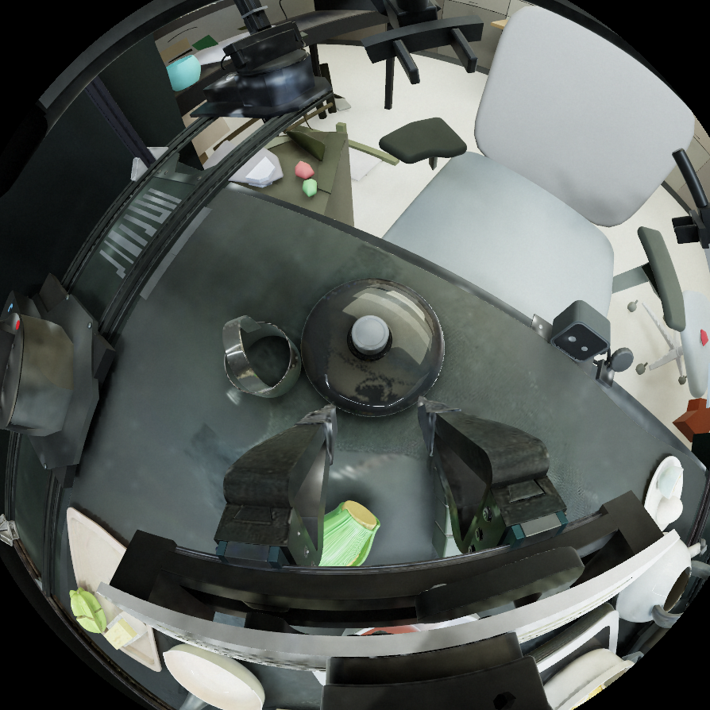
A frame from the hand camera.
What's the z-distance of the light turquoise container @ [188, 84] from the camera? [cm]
40.3
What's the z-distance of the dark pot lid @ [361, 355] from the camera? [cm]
20.8
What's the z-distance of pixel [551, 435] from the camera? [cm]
20.1
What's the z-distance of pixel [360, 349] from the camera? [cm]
19.7
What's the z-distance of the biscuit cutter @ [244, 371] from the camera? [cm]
16.1
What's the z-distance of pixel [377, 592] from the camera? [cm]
4.5
